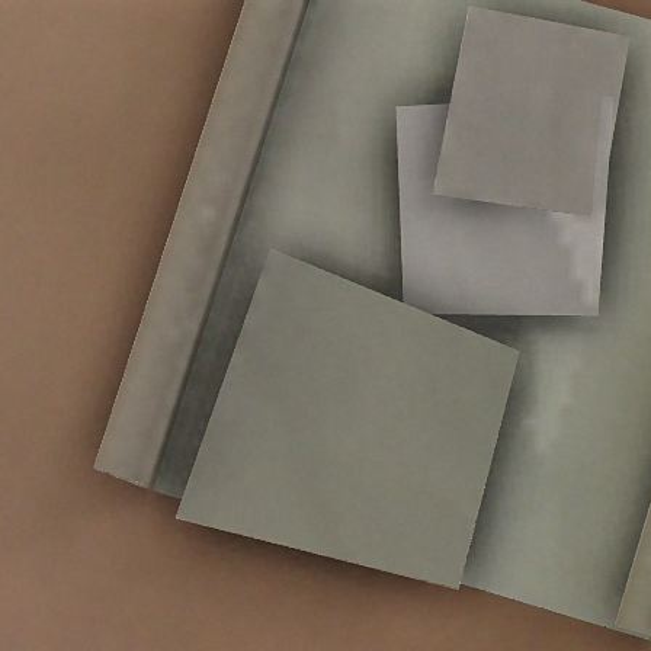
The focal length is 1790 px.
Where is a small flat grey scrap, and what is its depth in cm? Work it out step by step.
Pixel: (506, 109)
Edge pixels: (514, 206), (550, 21)
Apparent size = √((550 - 514)² + (206 - 21)²) = 188 px
True size ≈ 1.7 cm
Distance = focal length · true size / apparent size = 1790 · 1.7 / 188 = 16.2 cm
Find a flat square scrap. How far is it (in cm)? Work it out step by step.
Pixel: (310, 443)
Edge pixels: (222, 383), (492, 454)
Apparent size = √((492 - 222)² + (454 - 383)²) = 279 px
True size ≈ 2.5 cm
Distance = focal length · true size / apparent size = 1790 · 2.5 / 279 = 16.0 cm
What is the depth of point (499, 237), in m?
0.164
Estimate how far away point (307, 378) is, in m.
0.159
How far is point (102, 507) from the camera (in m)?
0.170
